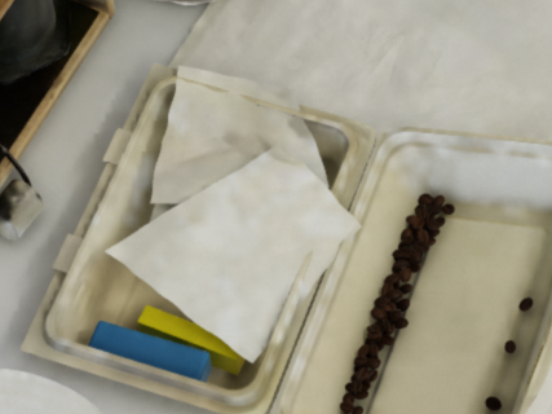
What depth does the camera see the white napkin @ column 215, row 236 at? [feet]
4.7 feet
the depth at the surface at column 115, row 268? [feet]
4.9 feet
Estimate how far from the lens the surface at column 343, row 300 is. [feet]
4.8 feet
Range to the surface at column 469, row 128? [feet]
5.1 feet
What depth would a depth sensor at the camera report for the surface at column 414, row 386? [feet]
4.7 feet
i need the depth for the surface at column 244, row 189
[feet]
4.8 feet
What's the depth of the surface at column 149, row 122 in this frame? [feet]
5.0 feet
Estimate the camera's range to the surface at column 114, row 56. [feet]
5.2 feet
